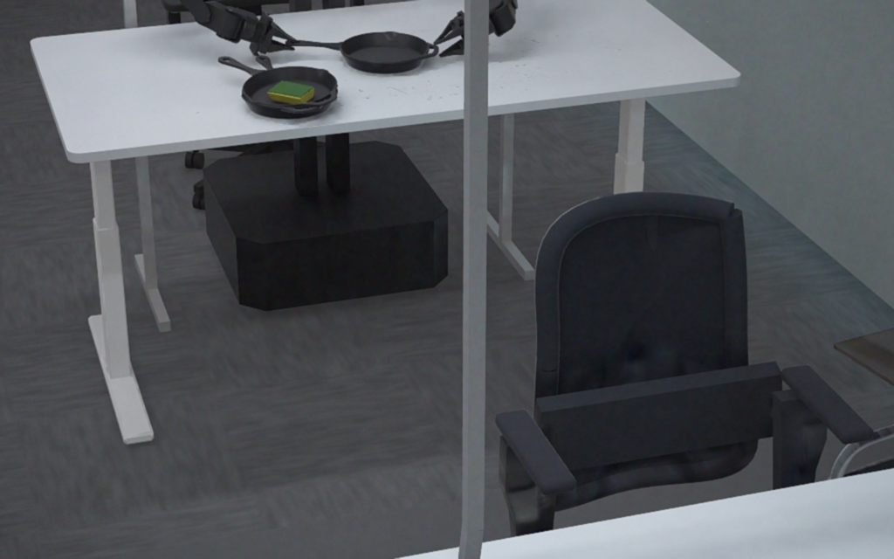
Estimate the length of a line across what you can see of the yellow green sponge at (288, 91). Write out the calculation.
Physical span ≈ 10.3 cm
Edges: (269, 88), (313, 96)
Span in the image = √((313 − 269)² + (96 − 88)²) = 45 px
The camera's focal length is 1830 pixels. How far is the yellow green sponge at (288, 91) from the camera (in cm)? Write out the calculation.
Distance = focal length × physical span / span in the image = 1830 × 10.3 / 45 = 418.9 cm
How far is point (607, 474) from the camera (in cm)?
336.3
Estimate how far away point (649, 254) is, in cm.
321.7
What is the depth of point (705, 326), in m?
3.283
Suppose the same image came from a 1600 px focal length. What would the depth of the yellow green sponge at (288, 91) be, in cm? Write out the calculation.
Distance = focal length × physical span / span in the image = 1600 × 10.3 / 45 = 366.2 cm
